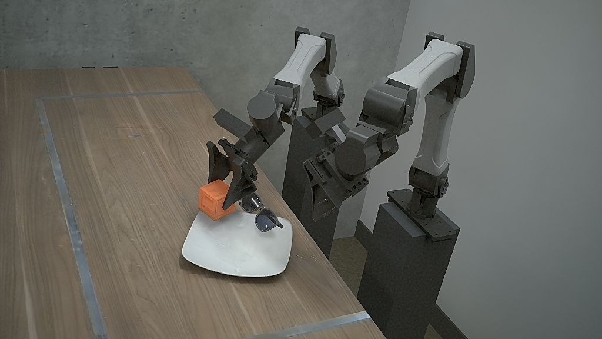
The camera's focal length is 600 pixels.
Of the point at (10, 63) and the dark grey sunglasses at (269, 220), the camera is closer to the dark grey sunglasses at (269, 220).
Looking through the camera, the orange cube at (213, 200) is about 1.21 m away.
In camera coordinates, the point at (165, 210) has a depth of 1.30 m.
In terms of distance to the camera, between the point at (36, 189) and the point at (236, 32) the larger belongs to the point at (236, 32).
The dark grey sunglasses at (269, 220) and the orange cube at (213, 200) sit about 0.13 m from each other.
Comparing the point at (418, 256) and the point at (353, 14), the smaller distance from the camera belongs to the point at (418, 256).
